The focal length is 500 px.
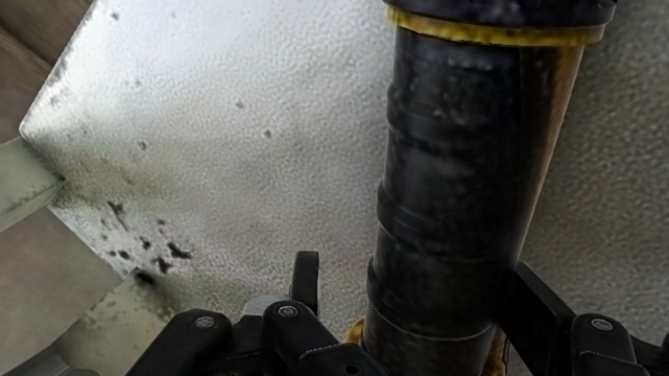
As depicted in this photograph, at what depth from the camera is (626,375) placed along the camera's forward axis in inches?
3.73

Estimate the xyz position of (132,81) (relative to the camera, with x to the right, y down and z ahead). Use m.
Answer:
(-0.085, -0.045, 0.208)

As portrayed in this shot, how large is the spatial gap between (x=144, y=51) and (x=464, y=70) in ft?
0.459

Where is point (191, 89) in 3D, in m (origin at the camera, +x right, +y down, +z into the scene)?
(-0.058, -0.040, 0.201)

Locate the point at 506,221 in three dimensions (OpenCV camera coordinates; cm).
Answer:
(4.5, 0.9, 13.2)

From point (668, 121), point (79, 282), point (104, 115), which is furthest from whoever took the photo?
point (79, 282)

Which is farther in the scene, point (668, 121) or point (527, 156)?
point (668, 121)

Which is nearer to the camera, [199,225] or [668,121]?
[668,121]

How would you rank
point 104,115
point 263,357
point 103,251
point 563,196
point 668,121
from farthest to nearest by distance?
point 103,251
point 104,115
point 563,196
point 668,121
point 263,357

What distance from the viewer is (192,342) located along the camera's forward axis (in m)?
0.103

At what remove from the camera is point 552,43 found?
10.6 cm

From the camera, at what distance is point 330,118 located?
0.615ft

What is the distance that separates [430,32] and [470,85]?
0.048ft

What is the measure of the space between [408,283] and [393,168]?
33mm

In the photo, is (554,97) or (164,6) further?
(164,6)

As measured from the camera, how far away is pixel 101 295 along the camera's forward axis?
34.0 cm

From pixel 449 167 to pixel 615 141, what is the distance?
0.229 feet

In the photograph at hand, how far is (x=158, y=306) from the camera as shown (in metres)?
0.265

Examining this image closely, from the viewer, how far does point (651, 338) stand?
0.610 feet

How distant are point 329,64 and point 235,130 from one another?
0.051 meters

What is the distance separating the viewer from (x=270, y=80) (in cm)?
18.8

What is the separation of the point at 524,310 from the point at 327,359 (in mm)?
78

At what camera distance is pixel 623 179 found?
163 millimetres
